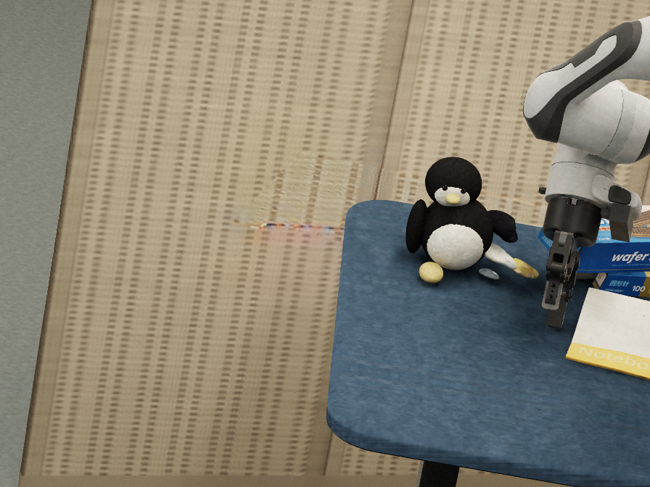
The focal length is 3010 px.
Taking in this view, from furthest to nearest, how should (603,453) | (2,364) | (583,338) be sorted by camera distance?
(2,364)
(583,338)
(603,453)

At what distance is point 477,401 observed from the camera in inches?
152.29

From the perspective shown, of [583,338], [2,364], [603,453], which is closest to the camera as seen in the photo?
[603,453]

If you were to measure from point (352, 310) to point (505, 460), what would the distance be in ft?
1.297

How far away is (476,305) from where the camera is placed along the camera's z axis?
4.127m

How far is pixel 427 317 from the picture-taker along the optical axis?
406.7cm

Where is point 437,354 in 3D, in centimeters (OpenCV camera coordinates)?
(14.9, 14.7, 397.0)

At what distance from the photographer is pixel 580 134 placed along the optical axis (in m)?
3.983

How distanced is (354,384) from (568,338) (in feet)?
1.222

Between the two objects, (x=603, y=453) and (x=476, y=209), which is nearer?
(x=603, y=453)

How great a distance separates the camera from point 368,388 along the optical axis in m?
3.852

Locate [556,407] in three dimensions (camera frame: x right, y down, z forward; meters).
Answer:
(0.298, 0.212, 3.887)

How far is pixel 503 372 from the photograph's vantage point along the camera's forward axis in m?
3.955

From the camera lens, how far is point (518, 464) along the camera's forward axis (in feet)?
12.313

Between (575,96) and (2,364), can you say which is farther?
(2,364)

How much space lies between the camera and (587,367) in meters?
4.007

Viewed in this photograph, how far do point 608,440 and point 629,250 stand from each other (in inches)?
17.56

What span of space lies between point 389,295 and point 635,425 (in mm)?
422

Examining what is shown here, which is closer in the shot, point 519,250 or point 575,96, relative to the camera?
point 575,96

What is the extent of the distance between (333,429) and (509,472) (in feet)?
0.747

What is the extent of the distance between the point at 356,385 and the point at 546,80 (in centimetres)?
48.7

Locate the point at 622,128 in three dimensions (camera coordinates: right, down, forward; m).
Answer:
(0.393, -0.152, 3.986)

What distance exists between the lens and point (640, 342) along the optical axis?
4.058m
